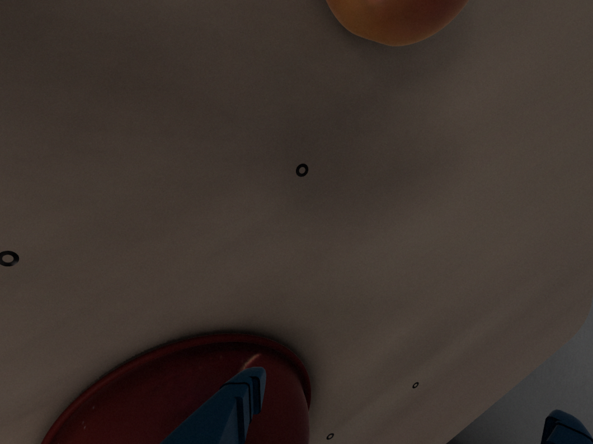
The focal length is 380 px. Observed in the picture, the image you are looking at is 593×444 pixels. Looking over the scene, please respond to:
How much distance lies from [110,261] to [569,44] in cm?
30.5

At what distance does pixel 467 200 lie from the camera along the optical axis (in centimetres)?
26.6

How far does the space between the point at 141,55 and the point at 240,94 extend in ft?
0.134

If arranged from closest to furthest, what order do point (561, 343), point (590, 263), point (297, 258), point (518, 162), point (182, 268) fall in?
point (182, 268), point (297, 258), point (518, 162), point (590, 263), point (561, 343)

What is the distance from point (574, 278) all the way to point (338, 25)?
1.256 feet

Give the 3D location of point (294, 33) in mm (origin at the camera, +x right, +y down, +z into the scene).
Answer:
(-1, -83, 169)

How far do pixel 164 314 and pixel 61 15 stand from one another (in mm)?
136

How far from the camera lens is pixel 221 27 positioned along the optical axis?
6.17 inches

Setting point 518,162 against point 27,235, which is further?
point 518,162

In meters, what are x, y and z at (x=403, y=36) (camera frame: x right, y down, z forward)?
(0.040, -0.070, 0.143)

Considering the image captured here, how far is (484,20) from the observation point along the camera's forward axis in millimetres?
208

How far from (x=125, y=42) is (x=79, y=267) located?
9.7 centimetres

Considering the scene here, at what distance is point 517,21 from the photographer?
0.716 feet

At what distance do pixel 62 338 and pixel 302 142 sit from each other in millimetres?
147

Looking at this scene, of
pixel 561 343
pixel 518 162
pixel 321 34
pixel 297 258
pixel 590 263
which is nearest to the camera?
pixel 321 34

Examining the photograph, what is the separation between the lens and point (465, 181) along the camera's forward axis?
0.841ft

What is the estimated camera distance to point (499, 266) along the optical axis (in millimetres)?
320

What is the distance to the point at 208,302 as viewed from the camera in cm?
21.0

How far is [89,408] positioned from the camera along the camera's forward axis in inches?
7.80

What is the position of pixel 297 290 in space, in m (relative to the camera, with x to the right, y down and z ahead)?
(0.001, 0.042, 0.233)

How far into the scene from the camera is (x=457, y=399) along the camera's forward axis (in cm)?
39.0

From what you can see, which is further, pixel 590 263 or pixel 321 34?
pixel 590 263

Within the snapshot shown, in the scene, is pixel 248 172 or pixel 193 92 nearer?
pixel 193 92
